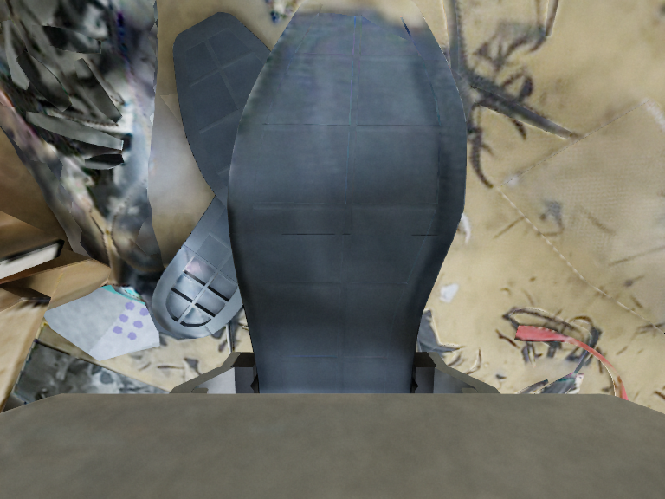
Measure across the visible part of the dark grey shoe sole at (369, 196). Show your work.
Actual size ~ 10.1 cm
Edge pixels: (227, 196), (464, 196)
Apparent size = 464 - 227 = 237 px
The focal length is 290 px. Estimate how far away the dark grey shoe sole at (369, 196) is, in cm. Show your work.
Depth = focal length * actual size / apparent size = 290 * 10.1 / 237 = 12.4 cm
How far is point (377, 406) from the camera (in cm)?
8.8
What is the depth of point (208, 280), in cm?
25.2
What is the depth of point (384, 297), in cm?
12.7
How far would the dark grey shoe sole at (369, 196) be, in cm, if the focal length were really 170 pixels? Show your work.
Depth = focal length * actual size / apparent size = 170 * 10.1 / 237 = 7.2 cm
